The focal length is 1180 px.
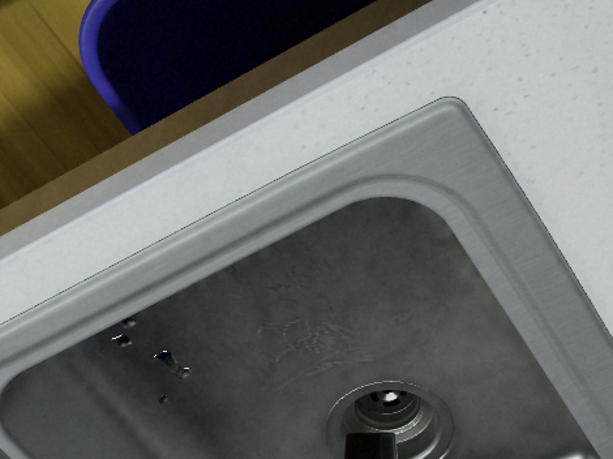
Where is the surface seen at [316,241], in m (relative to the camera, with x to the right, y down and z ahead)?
(0.008, 0.010, 0.909)

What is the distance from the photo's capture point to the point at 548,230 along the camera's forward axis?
75.1 cm

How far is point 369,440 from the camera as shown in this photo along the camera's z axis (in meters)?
0.160

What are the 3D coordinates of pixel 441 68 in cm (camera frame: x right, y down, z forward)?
(7.9, -9.5, 69.1)

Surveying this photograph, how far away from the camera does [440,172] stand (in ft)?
2.375

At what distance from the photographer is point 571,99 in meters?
0.700

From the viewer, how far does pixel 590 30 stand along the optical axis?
2.218ft

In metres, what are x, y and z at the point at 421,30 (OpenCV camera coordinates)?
(0.067, -0.115, 0.681)

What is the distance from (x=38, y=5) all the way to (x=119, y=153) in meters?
0.766

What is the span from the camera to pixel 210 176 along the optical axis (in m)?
0.734

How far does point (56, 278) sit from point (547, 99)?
0.333 meters

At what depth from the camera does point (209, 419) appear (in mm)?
1009

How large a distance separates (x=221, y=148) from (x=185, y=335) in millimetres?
278

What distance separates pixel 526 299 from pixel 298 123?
0.202m

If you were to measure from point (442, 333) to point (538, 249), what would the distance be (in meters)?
0.219

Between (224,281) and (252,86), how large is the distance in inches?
6.45

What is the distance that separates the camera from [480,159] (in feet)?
2.357

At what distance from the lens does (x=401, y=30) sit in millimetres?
698
